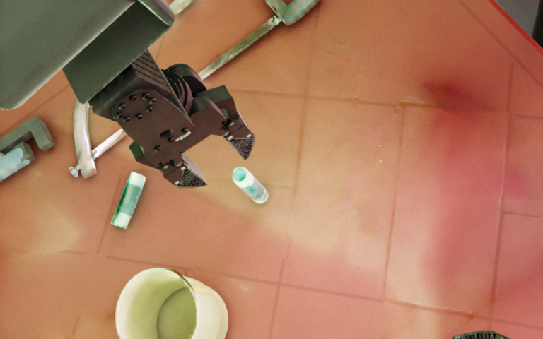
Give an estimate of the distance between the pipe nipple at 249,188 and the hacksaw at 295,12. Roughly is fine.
That's roughly 26 cm.
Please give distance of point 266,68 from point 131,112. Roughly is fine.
They're about 45 cm apart.
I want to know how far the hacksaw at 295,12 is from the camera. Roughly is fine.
Roughly 92 cm from the viewpoint.
